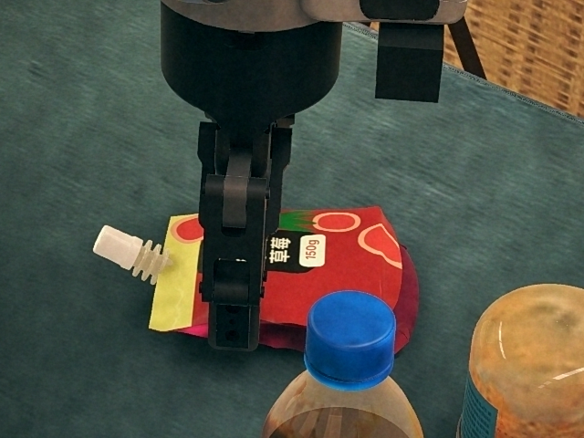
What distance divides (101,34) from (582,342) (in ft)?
1.354

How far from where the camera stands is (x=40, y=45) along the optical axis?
1.076 meters

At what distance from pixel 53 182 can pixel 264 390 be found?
0.584ft

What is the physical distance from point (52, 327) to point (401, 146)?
0.218 m

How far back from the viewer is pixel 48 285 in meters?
0.923

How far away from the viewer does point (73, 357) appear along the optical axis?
34.88 inches

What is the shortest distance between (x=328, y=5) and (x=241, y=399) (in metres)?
0.192

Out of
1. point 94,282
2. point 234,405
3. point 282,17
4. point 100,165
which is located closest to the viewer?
point 282,17

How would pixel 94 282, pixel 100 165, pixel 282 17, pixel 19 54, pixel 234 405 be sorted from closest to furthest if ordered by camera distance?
pixel 282 17 → pixel 234 405 → pixel 94 282 → pixel 100 165 → pixel 19 54

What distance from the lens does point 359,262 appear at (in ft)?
2.929

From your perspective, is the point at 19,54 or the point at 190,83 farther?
the point at 19,54

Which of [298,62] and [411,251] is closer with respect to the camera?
[298,62]

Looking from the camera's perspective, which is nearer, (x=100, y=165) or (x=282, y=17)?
(x=282, y=17)

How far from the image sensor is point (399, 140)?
1.020m

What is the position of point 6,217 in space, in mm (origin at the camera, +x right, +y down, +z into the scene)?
(-137, -1, 961)

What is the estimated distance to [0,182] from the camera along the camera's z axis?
98.2 cm

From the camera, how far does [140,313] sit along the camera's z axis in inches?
35.84

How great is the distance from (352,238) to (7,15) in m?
0.290

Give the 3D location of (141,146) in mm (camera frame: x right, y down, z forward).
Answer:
(-76, -37, 1009)

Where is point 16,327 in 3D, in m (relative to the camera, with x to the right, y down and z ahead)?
(-0.124, 0.049, 0.900)

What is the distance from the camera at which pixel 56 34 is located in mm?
1085

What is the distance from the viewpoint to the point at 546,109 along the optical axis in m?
1.046

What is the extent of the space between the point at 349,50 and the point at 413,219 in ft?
0.483
